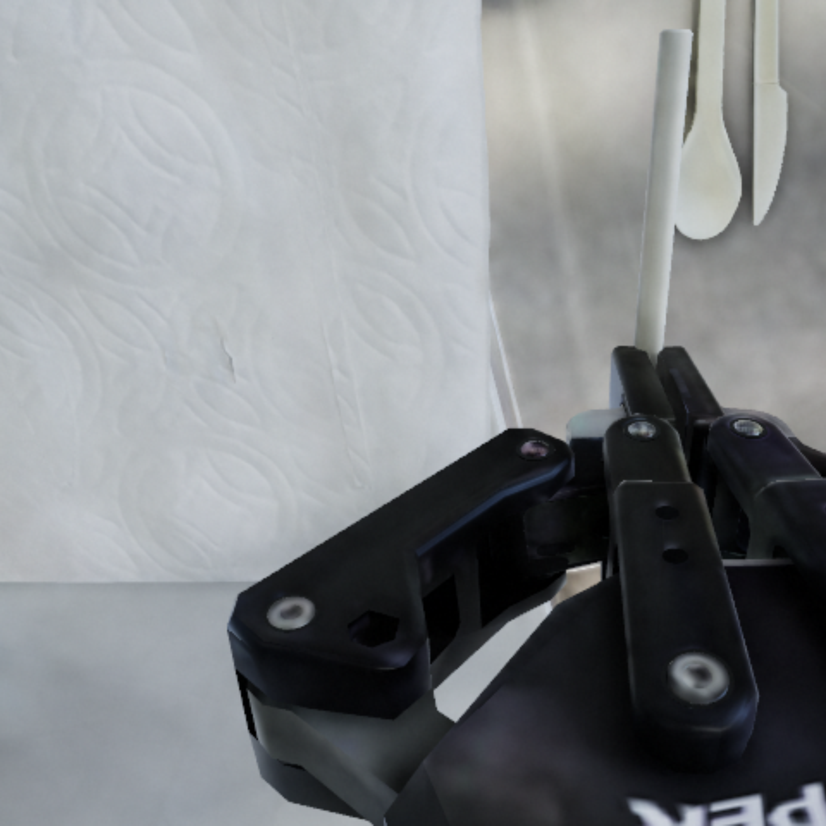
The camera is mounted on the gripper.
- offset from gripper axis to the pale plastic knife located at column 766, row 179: 10.0 cm right, 0.4 cm up
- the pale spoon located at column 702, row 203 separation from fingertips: 23.9 cm
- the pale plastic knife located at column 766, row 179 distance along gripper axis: 23.0 cm
